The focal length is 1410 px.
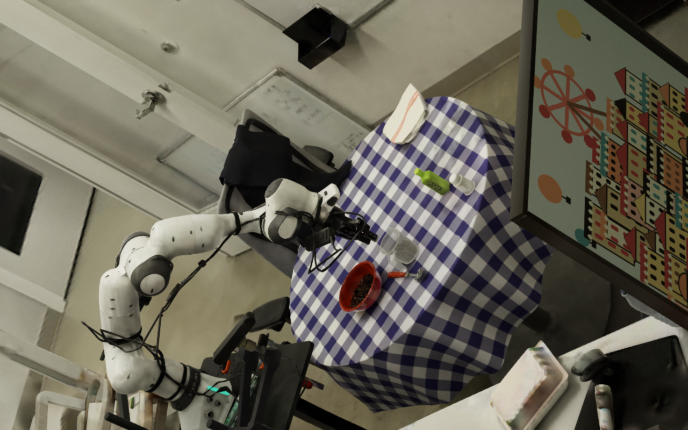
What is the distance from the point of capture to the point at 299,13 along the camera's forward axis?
551.4 cm

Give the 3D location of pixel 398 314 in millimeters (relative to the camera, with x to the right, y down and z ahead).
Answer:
(154, 285, 4039)

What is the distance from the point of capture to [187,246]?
12.699 feet

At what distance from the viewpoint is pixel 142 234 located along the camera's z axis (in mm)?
3949

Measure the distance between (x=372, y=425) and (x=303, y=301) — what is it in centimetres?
91.9

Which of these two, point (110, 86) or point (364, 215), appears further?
point (110, 86)

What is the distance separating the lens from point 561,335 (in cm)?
457.8

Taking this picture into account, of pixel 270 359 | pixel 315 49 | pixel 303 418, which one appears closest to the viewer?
pixel 270 359

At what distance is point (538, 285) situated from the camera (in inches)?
159.06

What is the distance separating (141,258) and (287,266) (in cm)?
92.8

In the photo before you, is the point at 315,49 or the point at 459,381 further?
the point at 315,49

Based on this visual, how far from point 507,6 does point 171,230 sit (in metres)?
2.043

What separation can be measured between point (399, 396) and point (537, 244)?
2.073ft

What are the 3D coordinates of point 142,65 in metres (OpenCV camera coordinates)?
(-0.787, -0.583, 5.526)

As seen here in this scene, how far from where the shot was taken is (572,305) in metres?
4.603

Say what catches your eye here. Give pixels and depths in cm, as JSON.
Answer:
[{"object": "dark grey gadget", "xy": [582, 368], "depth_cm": 315.0}, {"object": "red bowl", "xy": [344, 291], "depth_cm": 423.5}, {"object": "clear measuring cup", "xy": [388, 246], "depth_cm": 412.8}, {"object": "white towel", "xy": [406, 126], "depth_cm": 444.8}, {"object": "green bottle", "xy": [430, 178], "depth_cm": 408.4}, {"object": "white shaker bottle", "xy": [457, 178], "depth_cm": 399.8}]

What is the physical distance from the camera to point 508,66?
5.601 meters

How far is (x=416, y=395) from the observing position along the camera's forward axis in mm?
4201
